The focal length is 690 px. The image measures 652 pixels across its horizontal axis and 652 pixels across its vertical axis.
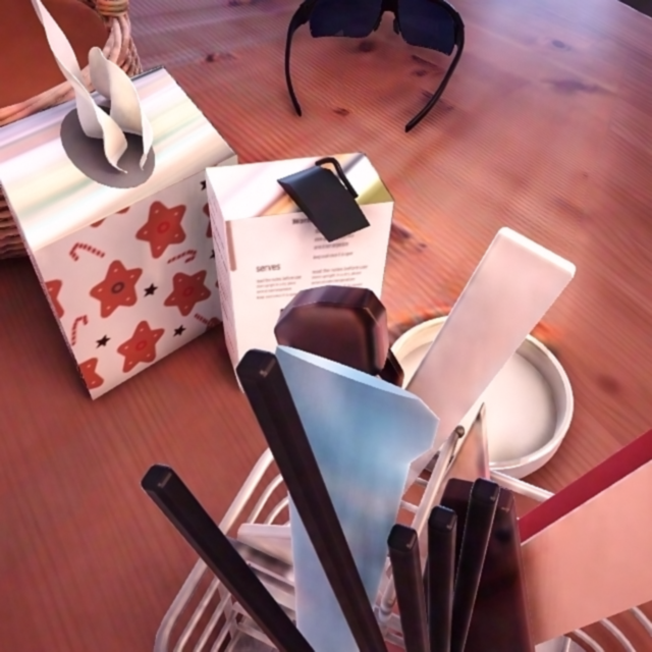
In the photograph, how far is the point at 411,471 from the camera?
0.237m

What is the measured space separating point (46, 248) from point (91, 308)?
4.6cm

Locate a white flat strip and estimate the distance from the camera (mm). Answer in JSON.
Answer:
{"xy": [459, 357], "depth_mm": 198}

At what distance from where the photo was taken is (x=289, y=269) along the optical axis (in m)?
0.310

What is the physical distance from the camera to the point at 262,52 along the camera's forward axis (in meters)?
0.629

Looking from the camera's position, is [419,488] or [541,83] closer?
[419,488]

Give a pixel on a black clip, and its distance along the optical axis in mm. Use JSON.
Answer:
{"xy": [330, 218], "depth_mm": 278}

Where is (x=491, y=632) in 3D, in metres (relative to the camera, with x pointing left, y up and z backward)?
(-0.038, -0.070, -0.157)

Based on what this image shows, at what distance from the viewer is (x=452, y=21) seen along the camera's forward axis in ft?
1.933

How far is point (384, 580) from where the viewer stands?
306mm

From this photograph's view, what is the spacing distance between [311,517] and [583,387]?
1.067 feet

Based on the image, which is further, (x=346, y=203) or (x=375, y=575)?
(x=346, y=203)

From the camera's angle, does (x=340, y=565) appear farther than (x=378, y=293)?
No

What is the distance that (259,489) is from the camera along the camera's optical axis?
1.110ft

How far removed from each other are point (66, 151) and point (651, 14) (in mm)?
842

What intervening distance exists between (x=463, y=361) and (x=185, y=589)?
0.345ft

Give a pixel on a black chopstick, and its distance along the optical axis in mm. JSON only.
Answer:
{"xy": [280, 632], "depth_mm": 117}

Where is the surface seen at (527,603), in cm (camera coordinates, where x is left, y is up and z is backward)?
(-4.3, -5.9, -14.7)

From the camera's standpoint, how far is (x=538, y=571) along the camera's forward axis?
0.149m

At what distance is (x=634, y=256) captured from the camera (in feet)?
1.495

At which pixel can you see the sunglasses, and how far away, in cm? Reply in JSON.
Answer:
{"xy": [354, 21], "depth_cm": 64.2}
